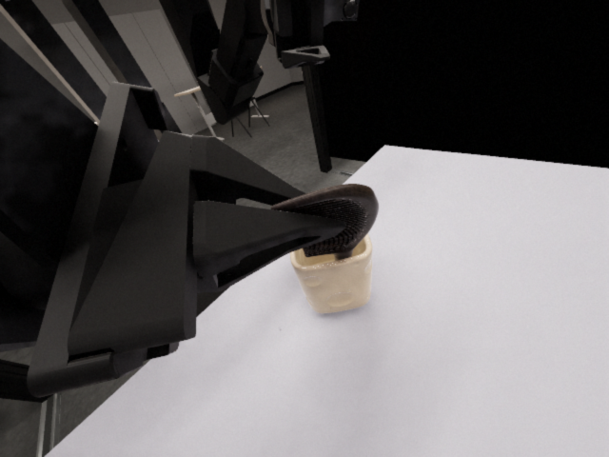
The camera is separated from the dark brown comb at [334, 200] by 8.7 centimetres.
Comparing how far the surface at [95, 244] and the surface at [498, 129] are from the camera, the farther is the surface at [498, 129].
The range from the camera to the surface at [119, 260] is 5.2 centimetres.
The camera sees the surface at [9, 412] at a depth of 89.8 centimetres.
